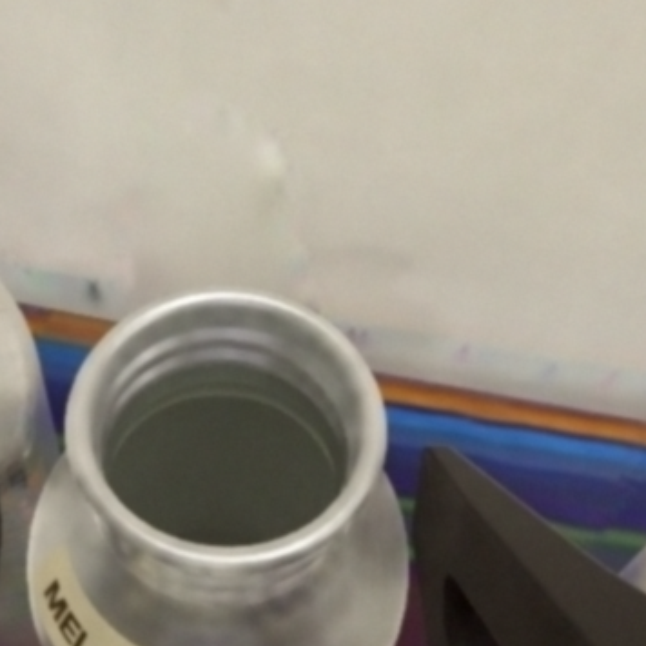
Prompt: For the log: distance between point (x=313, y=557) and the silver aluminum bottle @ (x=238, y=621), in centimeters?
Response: 1.4 cm

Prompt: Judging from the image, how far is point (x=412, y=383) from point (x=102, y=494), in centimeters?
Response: 19.6 cm

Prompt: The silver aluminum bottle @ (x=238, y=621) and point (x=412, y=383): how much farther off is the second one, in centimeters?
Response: 17.5 cm

